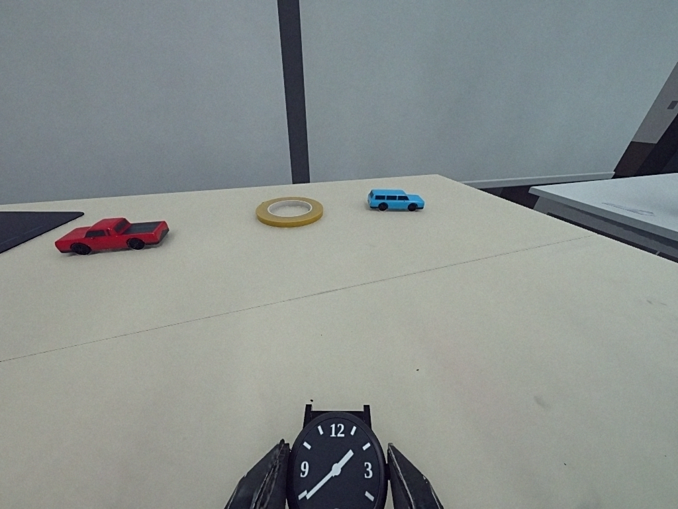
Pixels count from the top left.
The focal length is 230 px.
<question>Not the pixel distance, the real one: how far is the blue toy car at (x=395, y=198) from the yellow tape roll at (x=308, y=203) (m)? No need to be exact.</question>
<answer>0.16 metres</answer>
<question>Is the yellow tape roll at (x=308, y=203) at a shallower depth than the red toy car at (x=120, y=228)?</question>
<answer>No</answer>
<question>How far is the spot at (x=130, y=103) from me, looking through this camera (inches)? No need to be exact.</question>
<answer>19 inches</answer>
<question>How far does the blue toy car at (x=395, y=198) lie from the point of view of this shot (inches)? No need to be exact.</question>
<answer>17 inches</answer>
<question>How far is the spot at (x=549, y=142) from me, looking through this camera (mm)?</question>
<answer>924 millimetres</answer>
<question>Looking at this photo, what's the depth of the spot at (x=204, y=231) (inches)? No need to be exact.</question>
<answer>14 inches</answer>
